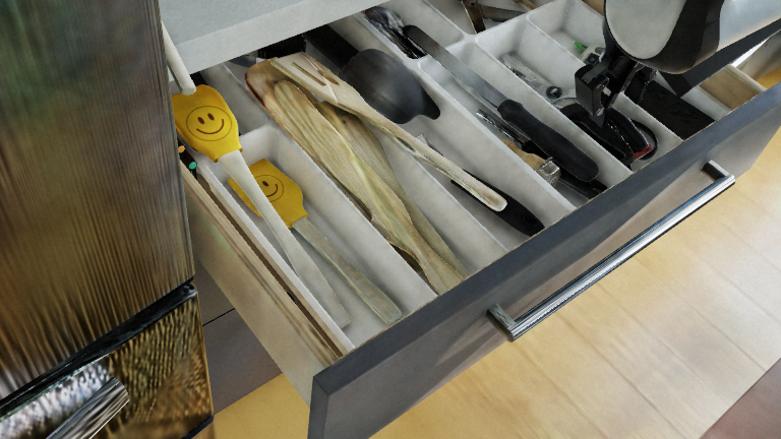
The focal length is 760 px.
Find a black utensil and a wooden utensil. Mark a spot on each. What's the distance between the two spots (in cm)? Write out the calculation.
Black utensil: at (378, 91), depth: about 84.2 cm
Wooden utensil: at (319, 81), depth: about 82.3 cm
Gap in the image plane: about 6.4 cm
Depth gap = 84.2 - 82.3 = 1.9 cm
Total distance = sqrt(gap in the image plane^2 + depth gap^2) = sqrt(6.4^2 + 1.9^2) = 6.7 cm
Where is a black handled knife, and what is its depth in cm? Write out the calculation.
Position in the image: (546, 141)
Edges: (405, 25), (595, 177)
Span in the image = sqrt((595 - 405)^2 + (177 - 25)^2) = 243 px
Actual span: about 29.5 cm
Depth = focal length * actual span / span in the image = 760 * 29.5 / 243 = 92.3 cm
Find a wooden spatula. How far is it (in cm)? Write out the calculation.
Position in the image: (354, 169)
Edges: (353, 194), (377, 175)
Span in the image = sqrt((377 - 353)^2 + (194 - 175)^2) = 31 px
Actual span: about 3.2 cm
Depth = focal length * actual span / span in the image = 760 * 3.2 / 31 = 78.5 cm
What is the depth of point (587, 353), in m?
1.607
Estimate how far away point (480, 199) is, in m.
0.779
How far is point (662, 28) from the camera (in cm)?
52.8
